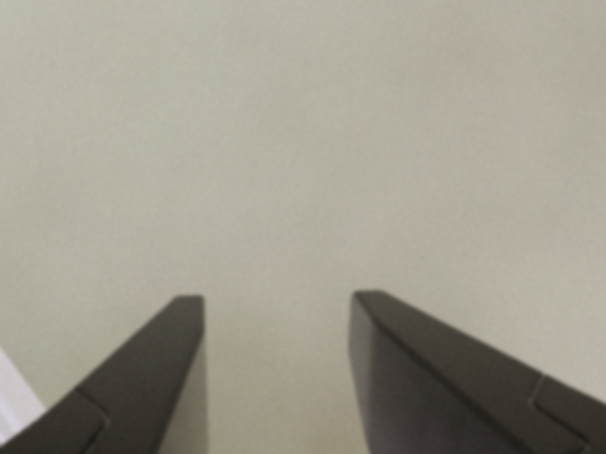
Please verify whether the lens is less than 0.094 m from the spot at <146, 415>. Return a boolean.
true
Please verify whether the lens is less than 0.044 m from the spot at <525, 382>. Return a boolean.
false
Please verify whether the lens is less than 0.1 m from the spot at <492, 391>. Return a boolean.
true
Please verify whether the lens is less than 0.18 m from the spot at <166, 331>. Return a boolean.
true
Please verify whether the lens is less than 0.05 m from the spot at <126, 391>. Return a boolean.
false
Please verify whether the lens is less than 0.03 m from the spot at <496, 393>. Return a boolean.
false
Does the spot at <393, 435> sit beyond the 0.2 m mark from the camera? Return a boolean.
false
